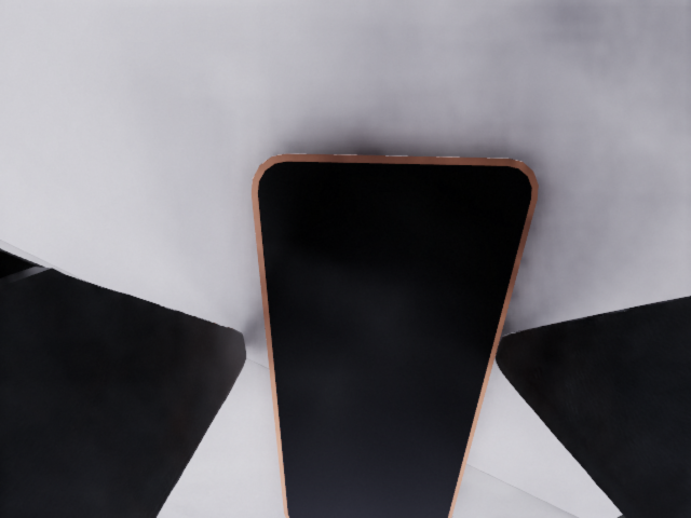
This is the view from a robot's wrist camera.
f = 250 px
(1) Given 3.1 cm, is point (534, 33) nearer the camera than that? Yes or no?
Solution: No
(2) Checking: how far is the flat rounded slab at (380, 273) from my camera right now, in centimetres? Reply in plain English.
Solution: The range from the camera to the flat rounded slab at (380, 273) is 7.4 cm.
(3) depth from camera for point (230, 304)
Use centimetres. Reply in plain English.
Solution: Point (230, 304) is at a depth of 8.8 cm.
